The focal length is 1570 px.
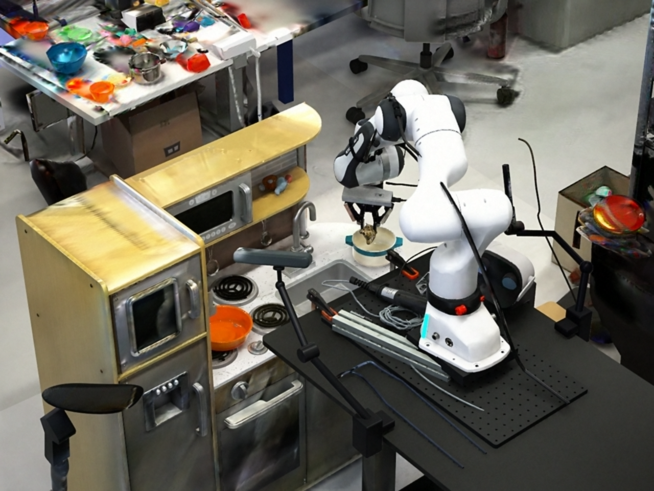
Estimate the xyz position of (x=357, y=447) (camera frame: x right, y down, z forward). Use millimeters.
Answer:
(69, 455, 3541)

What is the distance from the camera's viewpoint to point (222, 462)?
4.130 m

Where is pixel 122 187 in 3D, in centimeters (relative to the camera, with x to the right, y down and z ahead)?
(-50.7, -14.3, 389.6)

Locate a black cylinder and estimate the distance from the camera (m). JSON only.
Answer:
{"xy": [390, 293], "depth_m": 3.868}

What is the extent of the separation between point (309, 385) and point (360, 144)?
2.317 feet

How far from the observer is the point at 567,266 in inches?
207.99

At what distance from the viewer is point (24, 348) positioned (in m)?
4.981

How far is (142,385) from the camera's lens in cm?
378.8

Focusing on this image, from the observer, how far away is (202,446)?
13.278ft

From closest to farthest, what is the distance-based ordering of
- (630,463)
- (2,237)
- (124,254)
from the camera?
(630,463) < (124,254) < (2,237)

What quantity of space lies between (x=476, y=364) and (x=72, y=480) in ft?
4.035

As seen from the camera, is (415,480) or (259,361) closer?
(259,361)

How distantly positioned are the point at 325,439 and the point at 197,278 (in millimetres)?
854

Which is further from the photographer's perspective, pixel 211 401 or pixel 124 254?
pixel 211 401

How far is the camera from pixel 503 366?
3.699 m

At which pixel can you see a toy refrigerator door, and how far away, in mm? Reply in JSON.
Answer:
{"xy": [169, 296], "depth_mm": 3703}

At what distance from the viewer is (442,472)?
11.255 ft

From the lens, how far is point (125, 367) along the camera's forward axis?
3.717 metres

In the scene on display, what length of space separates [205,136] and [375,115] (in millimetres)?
2375
